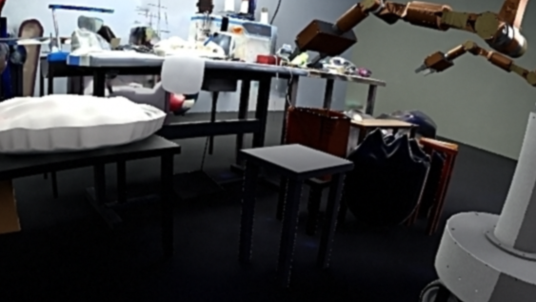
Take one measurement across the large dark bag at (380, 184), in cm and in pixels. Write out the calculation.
True size: about 48.3 cm
Edges: (368, 226), (395, 137)
Size in the image = sqrt((395 - 368)^2 + (226 - 137)^2) = 93 px
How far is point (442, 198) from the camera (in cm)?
181.2
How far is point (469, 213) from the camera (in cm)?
124.2
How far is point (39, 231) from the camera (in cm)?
129.5
